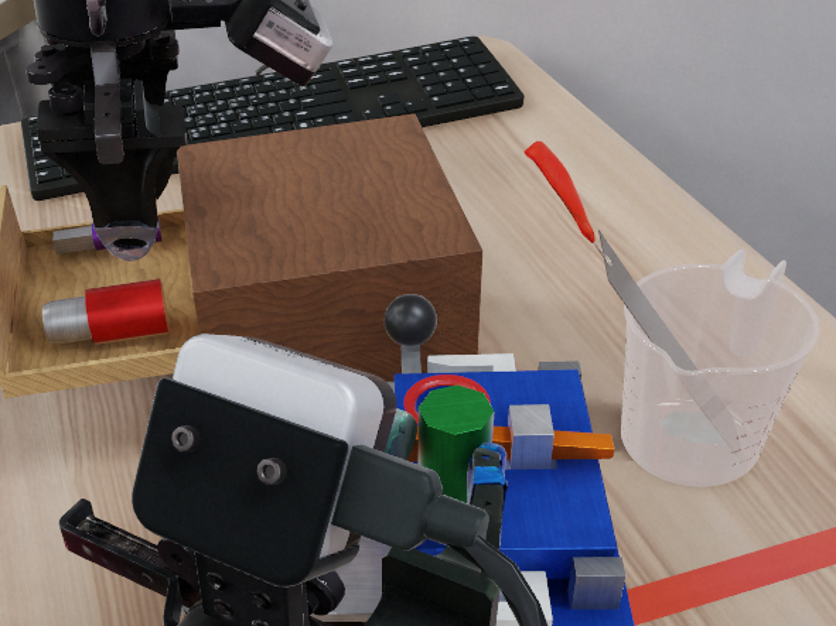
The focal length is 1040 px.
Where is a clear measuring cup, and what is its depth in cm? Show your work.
Location: (717, 332)
Endpoints: (709, 485), (725, 263)
Size in the image = sqrt((725 - 709)^2 + (485 - 263)^2) = 223 px
Physical size: about 11.7 cm
Distance from the camera = focal length * physical size / size in the image = 1040 * 11.7 / 223 = 54.6 cm
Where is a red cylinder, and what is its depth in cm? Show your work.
Location: (132, 301)
Endpoints: (43, 323), (166, 305)
Size in the image = sqrt((166 - 43)^2 + (323 - 305)^2) = 124 px
Physical size: about 6.5 cm
Distance from the camera = focal length * physical size / size in the image = 1040 * 6.5 / 124 = 54.5 cm
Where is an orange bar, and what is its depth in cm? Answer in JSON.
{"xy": [573, 443], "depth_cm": 36.9}
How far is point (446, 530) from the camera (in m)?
0.193
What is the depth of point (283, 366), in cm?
20.5
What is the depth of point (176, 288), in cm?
59.1
